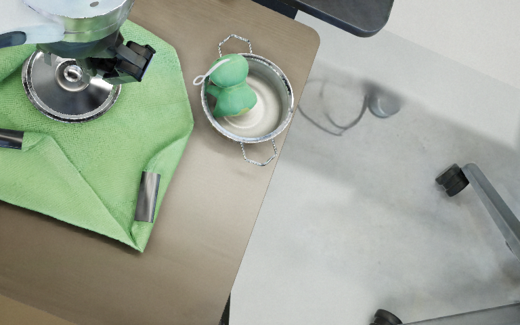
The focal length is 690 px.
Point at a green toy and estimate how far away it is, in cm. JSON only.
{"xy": [231, 68], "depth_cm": 68.8}
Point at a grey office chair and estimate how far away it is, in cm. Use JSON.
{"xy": [504, 219], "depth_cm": 144.4}
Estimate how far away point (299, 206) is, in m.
1.478
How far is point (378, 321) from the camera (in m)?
1.402
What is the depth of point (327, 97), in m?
1.565
